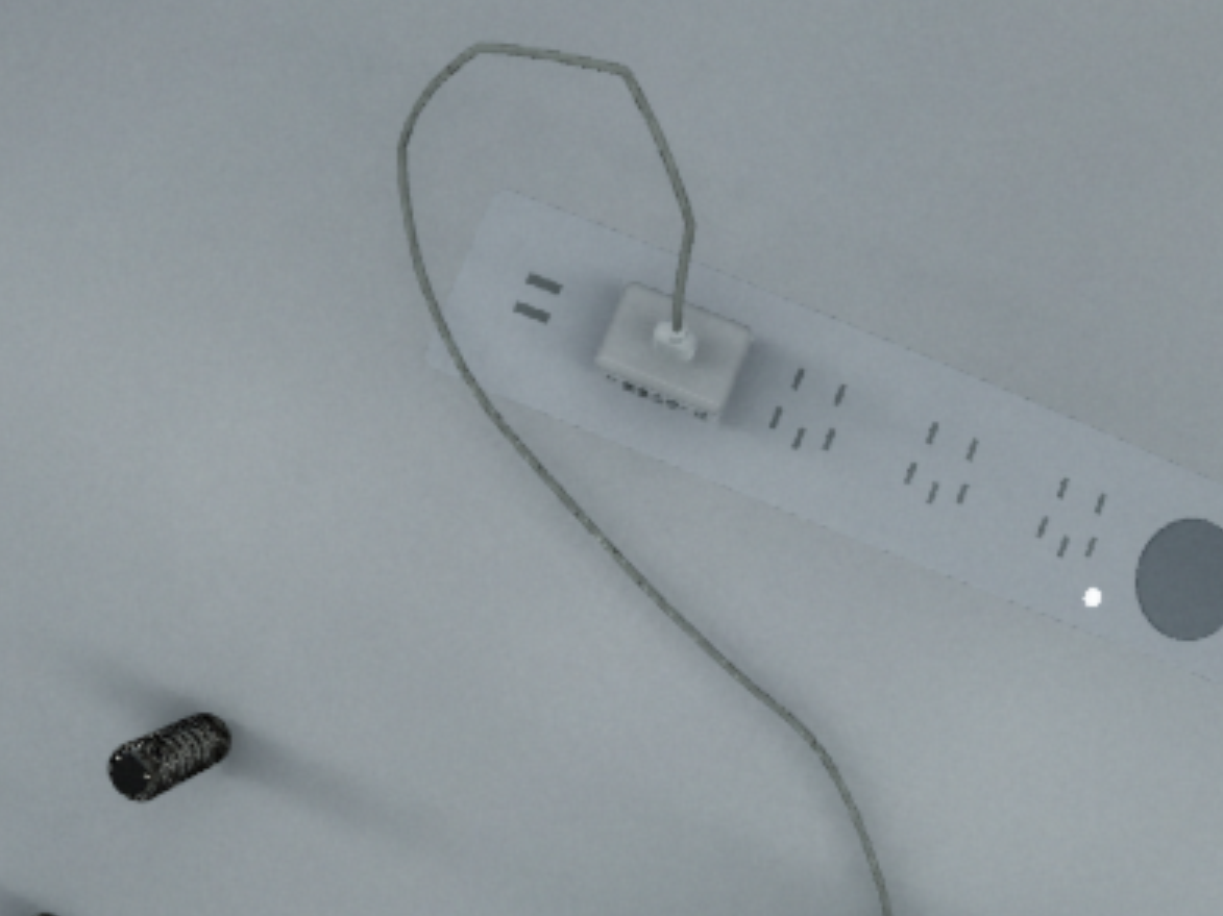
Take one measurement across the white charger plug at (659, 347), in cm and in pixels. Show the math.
Real size ≈ 3.6 cm
Edges: (606, 326), (736, 378)
Size in pixels = √((736 − 606)² + (378 − 326)²) = 140 px
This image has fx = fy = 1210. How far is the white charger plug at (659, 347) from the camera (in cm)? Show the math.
Distance = focal length × real size ÷ size in pixels = 1210 × 3.6 ÷ 140 = 31.1 cm
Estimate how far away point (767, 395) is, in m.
0.342
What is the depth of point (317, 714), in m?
0.337
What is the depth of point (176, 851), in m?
0.333
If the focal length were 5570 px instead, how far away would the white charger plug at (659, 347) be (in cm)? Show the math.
Distance = focal length × real size ÷ size in pixels = 5570 × 3.6 ÷ 140 = 143.2 cm
